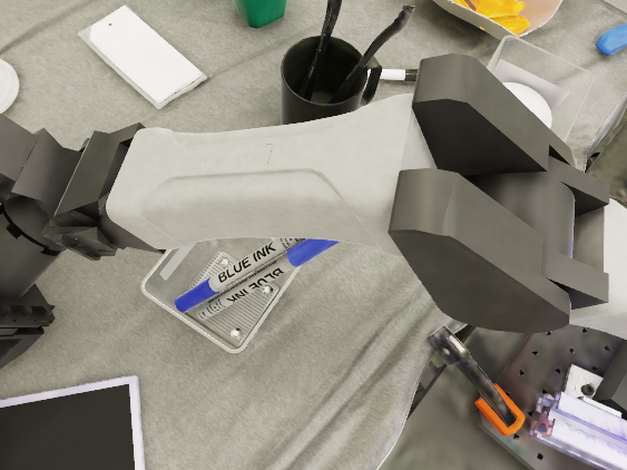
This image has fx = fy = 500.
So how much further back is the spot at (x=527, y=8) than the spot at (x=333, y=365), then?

17.9 cm

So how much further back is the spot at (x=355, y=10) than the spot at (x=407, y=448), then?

18.9 cm

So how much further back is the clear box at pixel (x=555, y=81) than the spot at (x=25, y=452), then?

14.0 cm

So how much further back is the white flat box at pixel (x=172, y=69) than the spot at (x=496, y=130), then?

35.3 cm

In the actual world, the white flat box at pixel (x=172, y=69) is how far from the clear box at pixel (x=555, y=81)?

42.7 cm

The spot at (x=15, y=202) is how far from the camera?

36.2 cm

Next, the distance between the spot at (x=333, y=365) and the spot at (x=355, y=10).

44.5 cm

